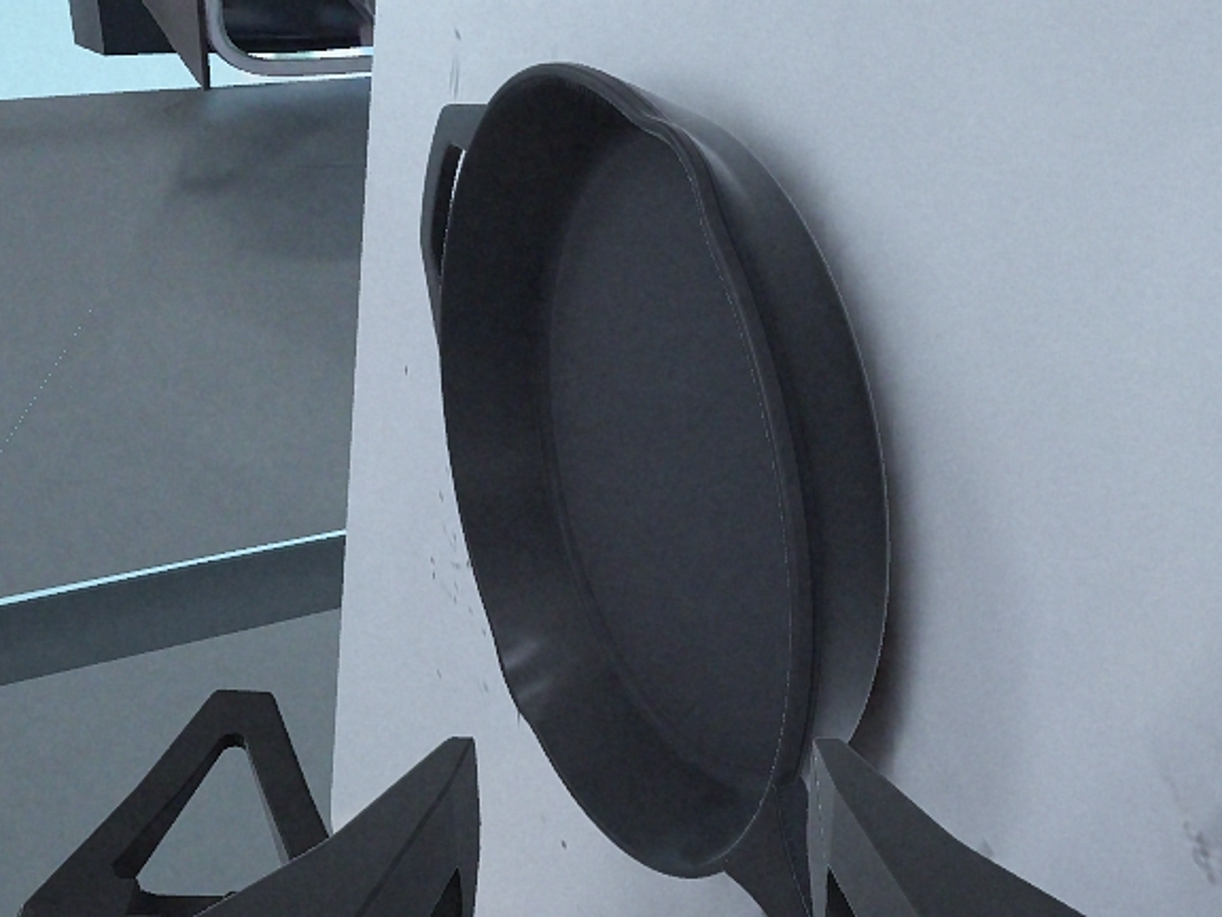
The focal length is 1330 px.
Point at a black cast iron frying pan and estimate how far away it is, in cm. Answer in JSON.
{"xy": [646, 474], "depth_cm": 40.5}
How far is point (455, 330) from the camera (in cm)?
45.3
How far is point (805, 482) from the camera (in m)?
0.27
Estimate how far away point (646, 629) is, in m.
0.42
